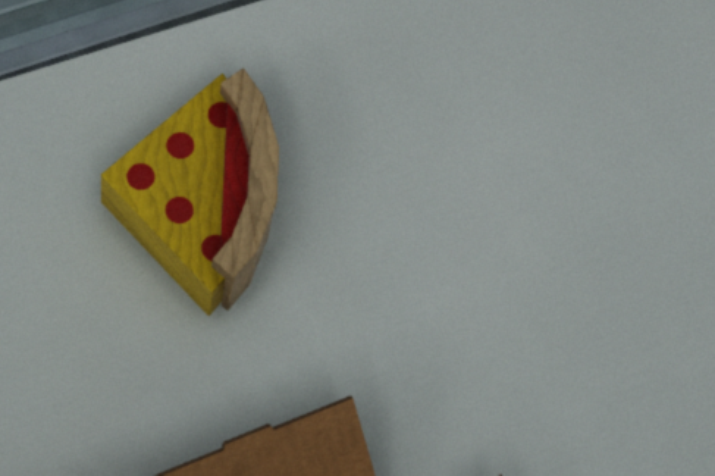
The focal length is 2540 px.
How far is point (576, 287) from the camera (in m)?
1.12
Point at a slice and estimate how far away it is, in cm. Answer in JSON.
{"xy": [166, 200], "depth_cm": 107.3}
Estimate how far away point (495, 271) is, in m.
1.11
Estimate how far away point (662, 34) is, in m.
1.16
